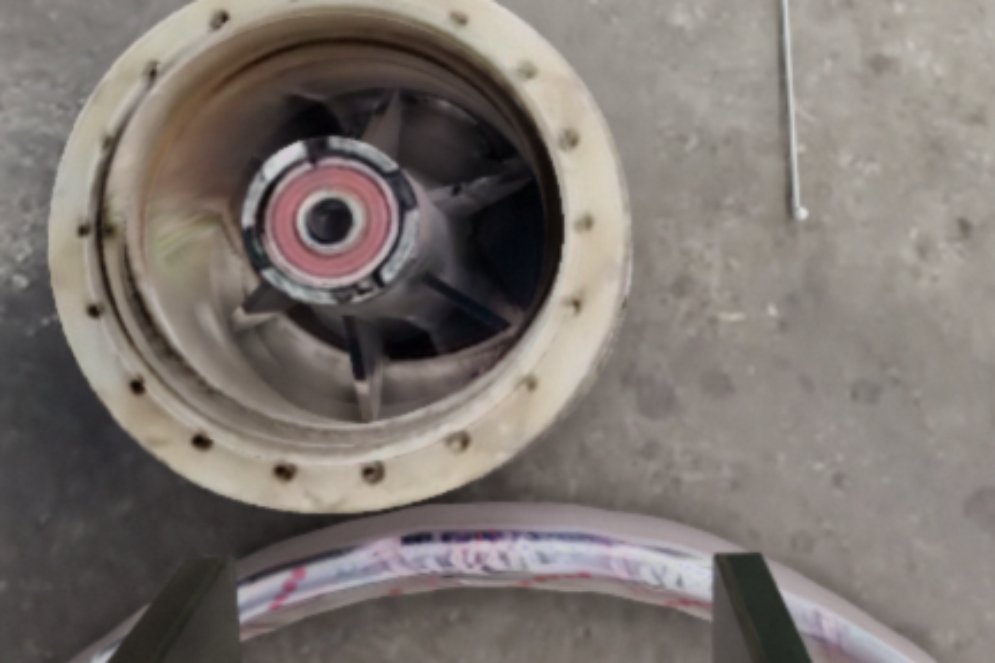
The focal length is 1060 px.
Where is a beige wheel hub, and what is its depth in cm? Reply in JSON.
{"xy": [314, 316], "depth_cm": 35.6}
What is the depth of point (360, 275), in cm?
28.8
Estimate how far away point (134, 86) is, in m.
0.301
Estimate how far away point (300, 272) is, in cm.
28.8
